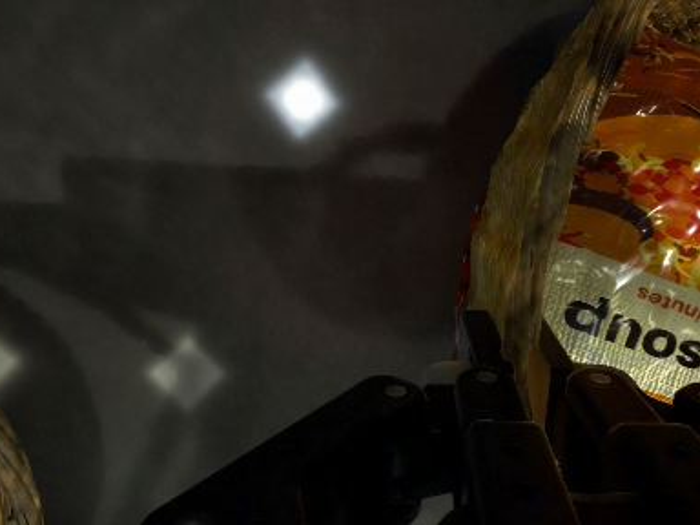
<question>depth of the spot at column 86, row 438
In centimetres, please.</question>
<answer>20.7</answer>
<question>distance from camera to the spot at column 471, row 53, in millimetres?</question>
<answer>243</answer>
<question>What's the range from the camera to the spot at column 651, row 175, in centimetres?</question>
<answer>17.9</answer>
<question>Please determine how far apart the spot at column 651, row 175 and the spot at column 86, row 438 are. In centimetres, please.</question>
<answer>19.5</answer>
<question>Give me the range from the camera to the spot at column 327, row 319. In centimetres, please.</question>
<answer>24.2</answer>
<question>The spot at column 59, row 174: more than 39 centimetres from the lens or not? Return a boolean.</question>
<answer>False</answer>
